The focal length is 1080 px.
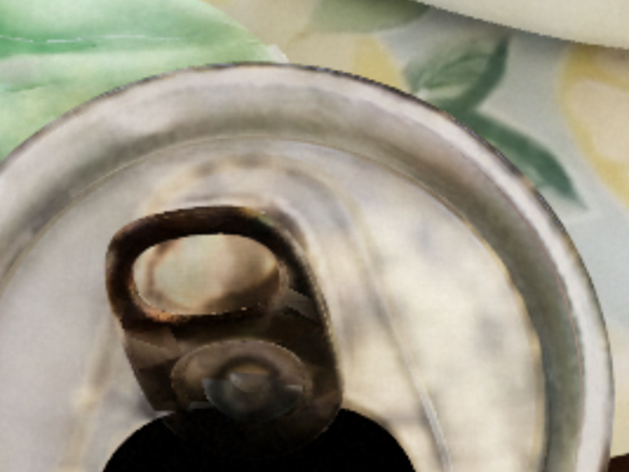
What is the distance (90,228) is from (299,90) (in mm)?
21

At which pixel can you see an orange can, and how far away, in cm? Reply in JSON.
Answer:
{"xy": [179, 456], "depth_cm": 9.5}

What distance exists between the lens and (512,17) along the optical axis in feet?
0.901

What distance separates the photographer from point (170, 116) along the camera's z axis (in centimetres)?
9.3

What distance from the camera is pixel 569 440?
8.2 centimetres

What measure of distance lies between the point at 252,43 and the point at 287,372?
0.567 feet

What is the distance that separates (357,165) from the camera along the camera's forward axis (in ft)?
0.308

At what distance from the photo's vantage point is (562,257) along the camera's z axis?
8.6 cm

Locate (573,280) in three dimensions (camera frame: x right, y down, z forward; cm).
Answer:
(2.0, 0.4, 8.5)

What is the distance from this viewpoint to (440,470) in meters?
0.082

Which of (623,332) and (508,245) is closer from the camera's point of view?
(508,245)

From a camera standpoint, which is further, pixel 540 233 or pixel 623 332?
pixel 623 332

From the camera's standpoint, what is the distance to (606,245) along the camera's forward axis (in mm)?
257

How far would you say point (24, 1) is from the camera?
254 millimetres

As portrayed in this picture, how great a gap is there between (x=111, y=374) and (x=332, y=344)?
1.9 cm

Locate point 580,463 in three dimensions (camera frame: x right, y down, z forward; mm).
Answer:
(20, 17, 80)
